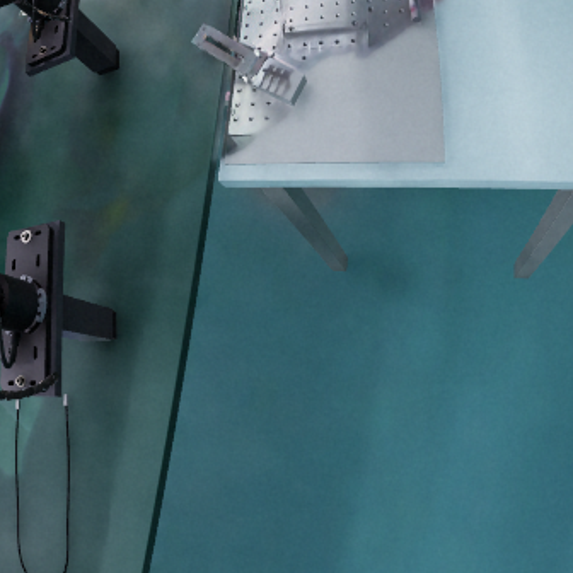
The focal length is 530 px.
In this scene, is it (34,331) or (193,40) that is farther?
(193,40)

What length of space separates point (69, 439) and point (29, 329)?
0.24 m

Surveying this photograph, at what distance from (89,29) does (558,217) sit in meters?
0.83

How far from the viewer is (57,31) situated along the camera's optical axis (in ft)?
2.14

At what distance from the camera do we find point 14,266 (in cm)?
58.6

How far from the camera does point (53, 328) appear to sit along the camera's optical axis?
22.04 inches

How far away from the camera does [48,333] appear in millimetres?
555

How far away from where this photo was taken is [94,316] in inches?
26.42

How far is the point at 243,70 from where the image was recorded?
72.5 centimetres

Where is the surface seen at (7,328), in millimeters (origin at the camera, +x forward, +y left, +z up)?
(526, 301, -52)

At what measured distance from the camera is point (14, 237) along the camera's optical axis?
0.59m

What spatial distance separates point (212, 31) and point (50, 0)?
25.4 centimetres

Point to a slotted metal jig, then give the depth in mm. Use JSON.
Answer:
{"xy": [278, 84], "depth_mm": 731}

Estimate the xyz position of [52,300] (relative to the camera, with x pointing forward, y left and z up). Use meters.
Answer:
(0.568, 0.266, -0.021)

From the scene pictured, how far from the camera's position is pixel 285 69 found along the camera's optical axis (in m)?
0.73

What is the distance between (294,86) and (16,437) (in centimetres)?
67.8
